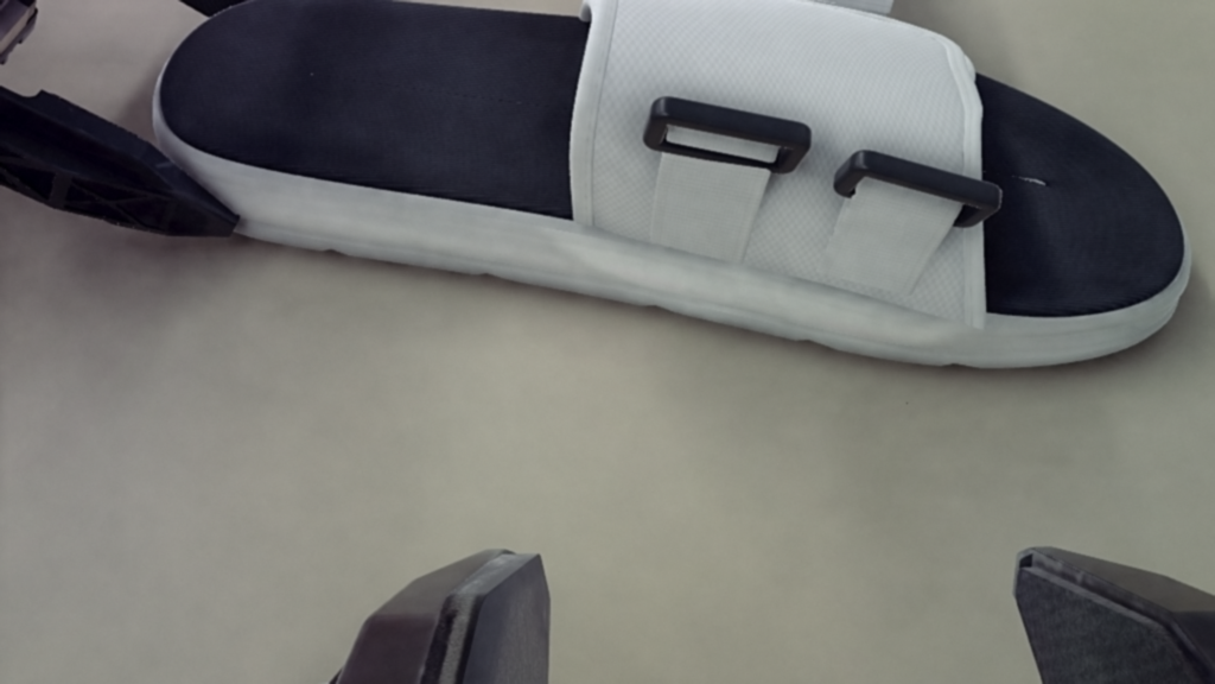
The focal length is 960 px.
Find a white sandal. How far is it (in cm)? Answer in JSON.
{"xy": [892, 247], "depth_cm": 21.3}
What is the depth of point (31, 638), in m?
0.191
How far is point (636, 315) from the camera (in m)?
0.245
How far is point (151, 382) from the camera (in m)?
0.230
